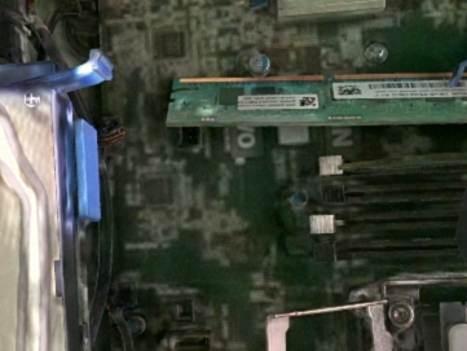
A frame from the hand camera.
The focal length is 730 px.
Euclidean distance, fingertips → the green ram stick near <271, 100>?
A. 84mm
B. 166mm
=> B
What's the lateral misalignment of point <264, 157> relative to the jaws?
A. 48mm left
B. 48mm right
=> B
How much farther forward along the approach axis is point <264, 157> than the fingertips?
A. 157mm
B. 305mm
C. 593mm
=> A
